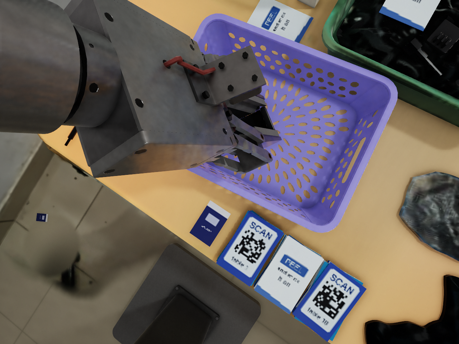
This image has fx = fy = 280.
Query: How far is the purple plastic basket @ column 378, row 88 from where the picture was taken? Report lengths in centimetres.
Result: 30.3 cm
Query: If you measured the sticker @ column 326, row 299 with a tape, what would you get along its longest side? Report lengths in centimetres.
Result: 7.8 cm
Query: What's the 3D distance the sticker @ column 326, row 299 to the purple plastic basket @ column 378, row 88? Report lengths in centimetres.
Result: 25.1 cm
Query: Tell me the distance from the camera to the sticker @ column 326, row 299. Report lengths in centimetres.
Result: 32.9 cm
